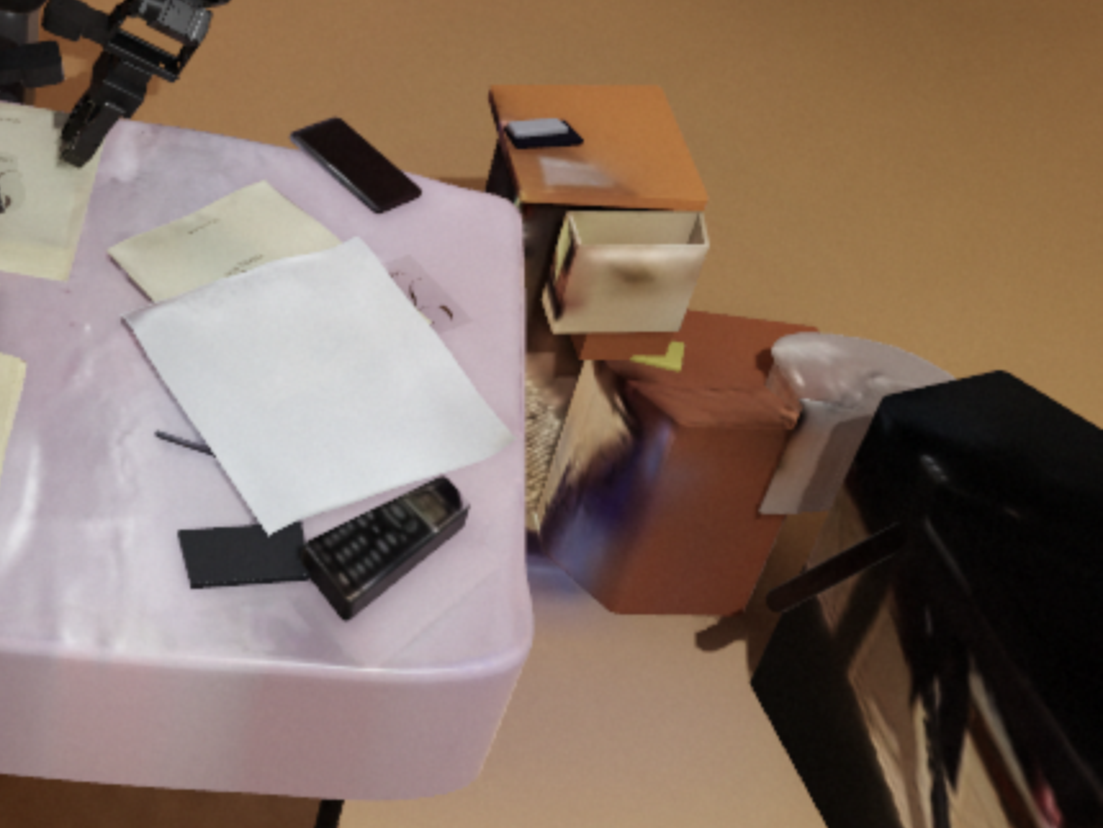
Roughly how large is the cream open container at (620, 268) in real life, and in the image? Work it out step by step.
Real span ≈ 19.9 cm
Opposite edges: (550, 272), (699, 272)
Apparent span = 699 − 550 = 149 px
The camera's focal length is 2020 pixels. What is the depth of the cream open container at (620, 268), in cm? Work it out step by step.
Distance from the camera = focal length × real span ÷ apparent span = 2020 × 19.9 ÷ 149 = 269.8 cm
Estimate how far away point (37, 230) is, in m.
2.392
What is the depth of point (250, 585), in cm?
204.0
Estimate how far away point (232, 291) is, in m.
2.339
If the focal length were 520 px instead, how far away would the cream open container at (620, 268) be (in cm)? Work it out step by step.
Distance from the camera = focal length × real span ÷ apparent span = 520 × 19.9 ÷ 149 = 69.4 cm
